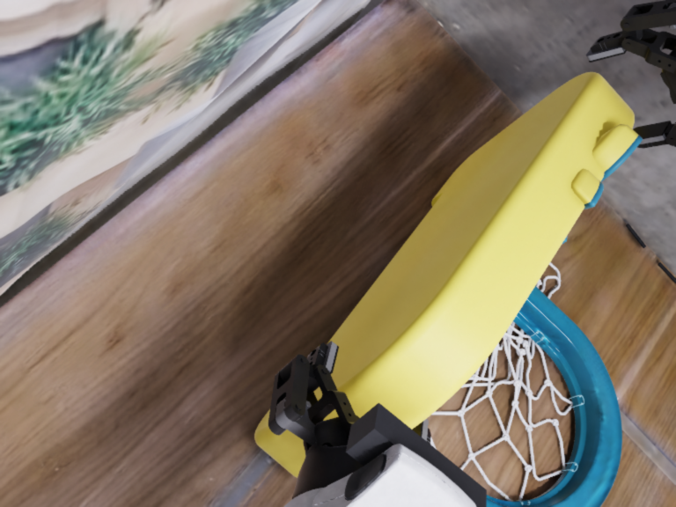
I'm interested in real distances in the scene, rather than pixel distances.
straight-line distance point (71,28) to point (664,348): 96.6 cm
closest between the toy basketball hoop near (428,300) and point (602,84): the toy basketball hoop near (428,300)
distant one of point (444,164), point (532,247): point (444,164)
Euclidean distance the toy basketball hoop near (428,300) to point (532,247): 10.2 cm
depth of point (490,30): 119.2 cm
